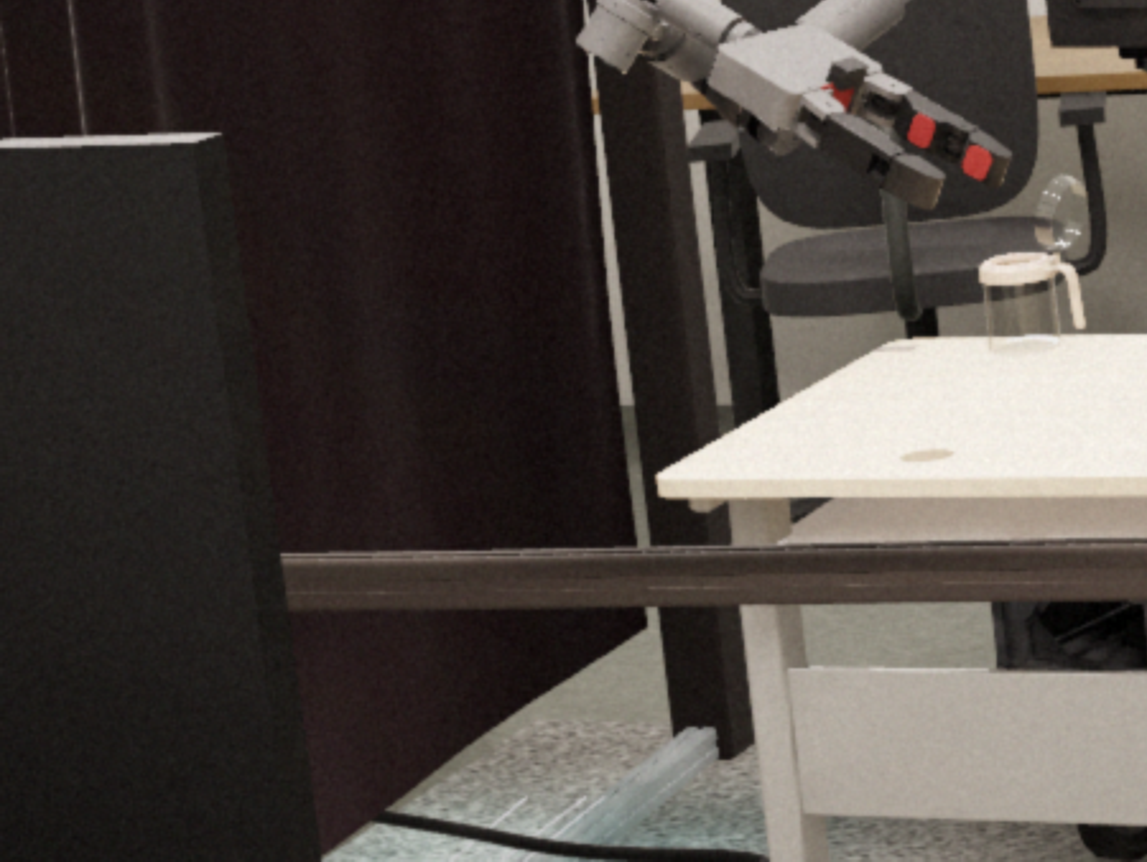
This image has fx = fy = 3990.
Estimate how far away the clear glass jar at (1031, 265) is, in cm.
416.9
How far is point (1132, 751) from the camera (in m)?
3.77
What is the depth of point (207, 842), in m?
2.05
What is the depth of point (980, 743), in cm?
383.7
